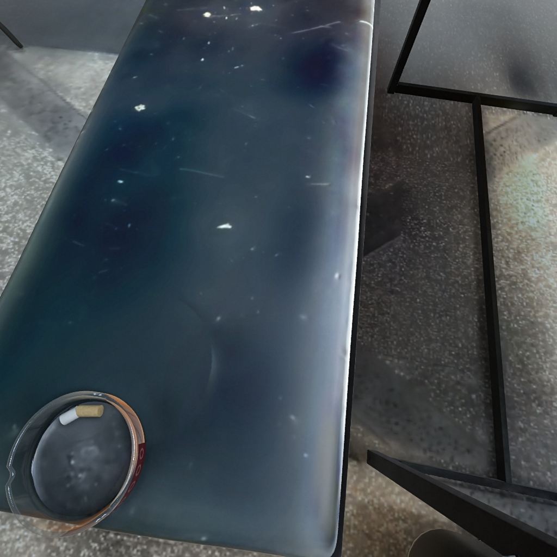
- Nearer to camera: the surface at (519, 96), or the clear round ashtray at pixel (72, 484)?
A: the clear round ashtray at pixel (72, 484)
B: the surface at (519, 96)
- A
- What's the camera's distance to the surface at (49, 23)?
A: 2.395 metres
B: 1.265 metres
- B
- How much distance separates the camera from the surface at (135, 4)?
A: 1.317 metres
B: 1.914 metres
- A
